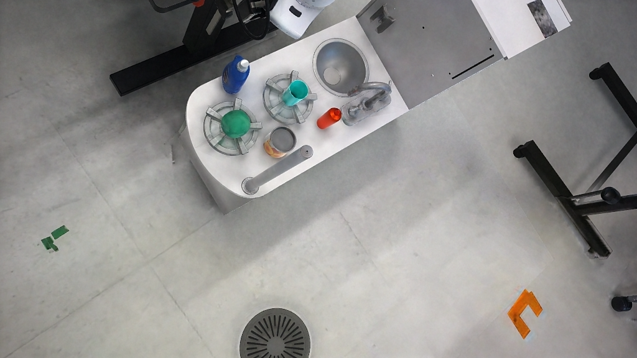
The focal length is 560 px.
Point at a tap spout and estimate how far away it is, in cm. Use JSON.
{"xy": [371, 85], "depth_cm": 131.4}
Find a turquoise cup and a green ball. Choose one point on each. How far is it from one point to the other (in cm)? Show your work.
Turquoise cup: at (297, 88), depth ≈ 136.7 cm
Green ball: at (232, 128), depth ≈ 126.0 cm
Difference across the image ≈ 18.1 cm
Depth difference = 136.7 - 126.0 = 10.7 cm
Straight-line distance = √(difference across the image² + depth difference²) = √(18.1² + 10.7²) = 21.0 cm
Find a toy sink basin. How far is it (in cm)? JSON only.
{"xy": [337, 65], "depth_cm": 154.4}
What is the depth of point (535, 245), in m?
2.193
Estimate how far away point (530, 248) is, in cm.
218.1
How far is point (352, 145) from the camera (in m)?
1.963
